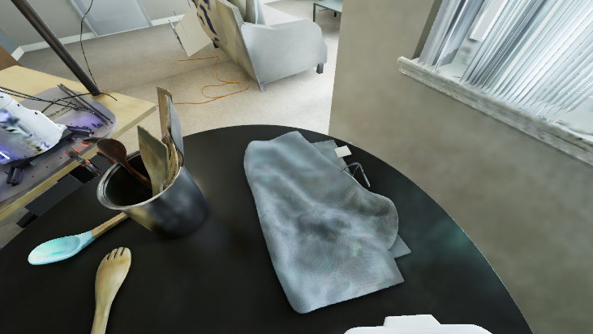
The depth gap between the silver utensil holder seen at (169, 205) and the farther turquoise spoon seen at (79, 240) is 0.074 metres.
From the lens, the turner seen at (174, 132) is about 0.289 metres away.
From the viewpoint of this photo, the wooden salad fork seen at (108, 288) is 0.380 metres away.
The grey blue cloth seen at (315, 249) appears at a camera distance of 0.418 metres.
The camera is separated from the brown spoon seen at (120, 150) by 0.364 metres.
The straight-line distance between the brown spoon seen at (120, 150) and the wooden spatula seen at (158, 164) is 0.146 metres.
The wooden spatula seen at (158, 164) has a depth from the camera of 0.290 metres.
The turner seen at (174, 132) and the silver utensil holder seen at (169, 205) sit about 0.155 metres from each other.
